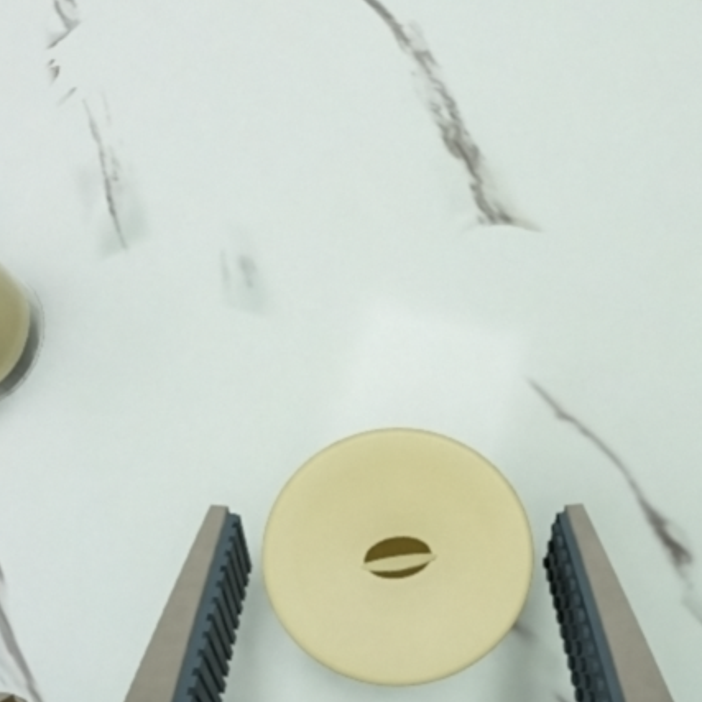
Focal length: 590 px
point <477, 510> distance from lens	10.5 centimeters
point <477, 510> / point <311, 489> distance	3.0 centimeters
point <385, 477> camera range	10.9 centimeters
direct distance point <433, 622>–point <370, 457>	3.3 centimeters
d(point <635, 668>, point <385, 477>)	5.8 centimeters
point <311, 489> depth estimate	10.8 centimeters
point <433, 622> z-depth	10.0 centimeters
